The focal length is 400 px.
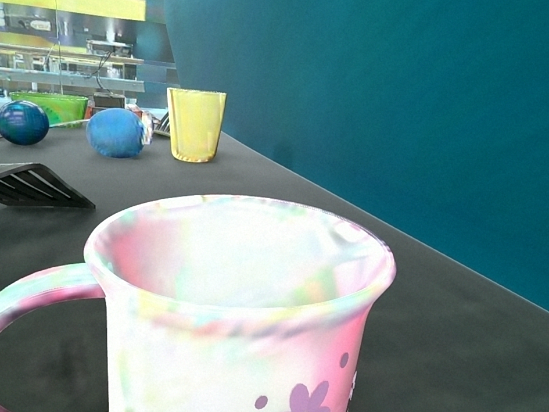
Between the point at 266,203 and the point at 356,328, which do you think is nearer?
the point at 356,328

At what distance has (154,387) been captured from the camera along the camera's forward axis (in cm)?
7.9

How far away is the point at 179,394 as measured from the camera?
7.7 centimetres

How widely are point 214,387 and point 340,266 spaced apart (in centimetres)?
5.4

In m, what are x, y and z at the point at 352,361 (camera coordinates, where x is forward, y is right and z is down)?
(0.092, 0.018, 0.036)

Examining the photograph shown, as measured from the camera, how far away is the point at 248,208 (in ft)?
0.437

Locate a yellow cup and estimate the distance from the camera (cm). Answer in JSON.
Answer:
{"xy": [193, 114], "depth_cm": 47.6}

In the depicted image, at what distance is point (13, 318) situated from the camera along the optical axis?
0.076m

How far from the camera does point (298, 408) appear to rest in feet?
0.265

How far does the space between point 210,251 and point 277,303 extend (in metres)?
0.029

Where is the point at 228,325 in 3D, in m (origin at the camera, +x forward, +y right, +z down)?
(0.067, -0.008, 0.020)

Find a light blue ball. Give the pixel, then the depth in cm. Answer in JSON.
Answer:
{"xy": [107, 136], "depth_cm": 46.9}

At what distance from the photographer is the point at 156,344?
0.075 m

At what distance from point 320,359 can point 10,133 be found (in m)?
0.523

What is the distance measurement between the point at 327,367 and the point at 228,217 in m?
0.063

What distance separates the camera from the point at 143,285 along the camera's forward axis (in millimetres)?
115

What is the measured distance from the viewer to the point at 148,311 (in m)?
0.069

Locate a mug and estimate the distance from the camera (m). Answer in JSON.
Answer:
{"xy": [201, 306], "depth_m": 0.066}

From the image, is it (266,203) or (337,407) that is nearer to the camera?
(337,407)
